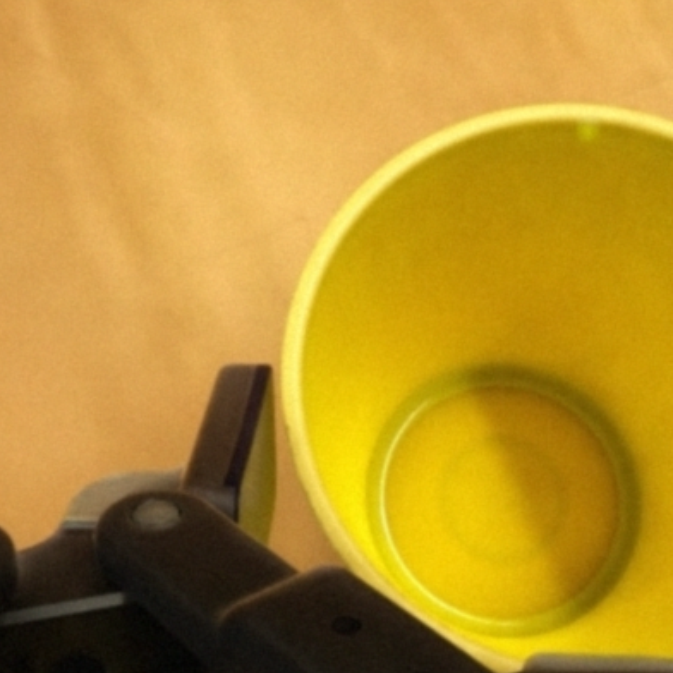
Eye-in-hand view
**Question:** How far away does the spot at pixel column 141, row 560 sit from the point where this was shot?
**Answer:** 105 mm.

**Question:** whats closer to the camera the spot at pixel column 74, row 47 or the spot at pixel column 447, row 330
**Answer:** The spot at pixel column 447, row 330.

**Question:** The spot at pixel column 308, row 315: less than 100 mm from camera? (Y/N)
**Answer:** N.

**Question:** How far is the spot at pixel column 514, row 342 located from the spot at pixel column 670, row 76?
**Answer:** 82 mm.

**Question:** Compute the depth of the spot at pixel column 670, row 76 in camera coordinates.
**Answer:** 254 mm.

**Question:** Which of the spot at pixel column 514, row 342 or the spot at pixel column 610, row 172 is the shorter distance from the camera?
**Answer:** The spot at pixel column 610, row 172.

